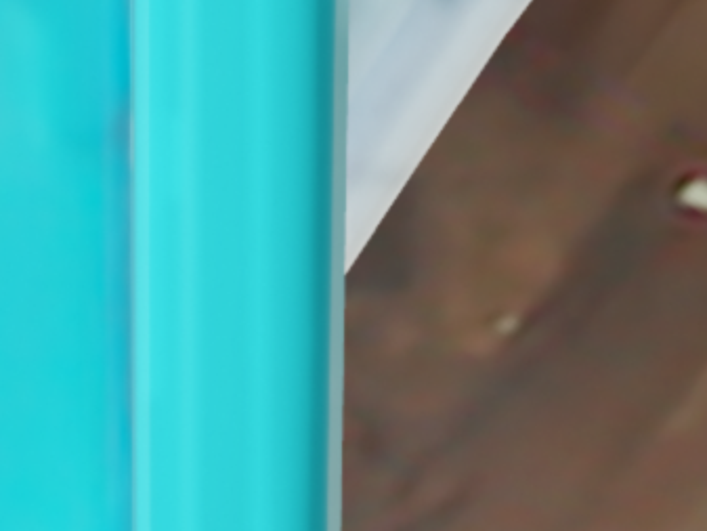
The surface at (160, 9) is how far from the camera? Roughly 0.095 metres.
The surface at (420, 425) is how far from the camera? Roughly 0.977 metres.
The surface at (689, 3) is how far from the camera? Roughly 0.953 metres.
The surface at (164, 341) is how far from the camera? Roughly 0.096 metres.
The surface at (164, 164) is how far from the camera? Roughly 0.095 metres.
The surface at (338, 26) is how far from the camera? Roughly 0.098 metres.
